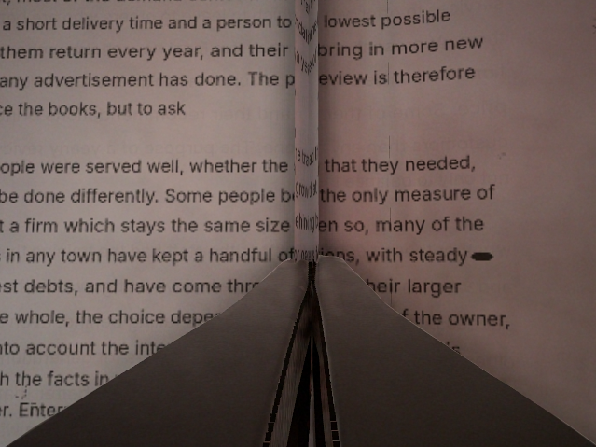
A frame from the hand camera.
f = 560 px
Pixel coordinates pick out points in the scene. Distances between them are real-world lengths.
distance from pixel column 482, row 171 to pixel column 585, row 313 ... 0.03 m
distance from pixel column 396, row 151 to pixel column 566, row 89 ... 0.03 m
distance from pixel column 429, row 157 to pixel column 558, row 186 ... 0.02 m
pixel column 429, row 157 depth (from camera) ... 0.10 m
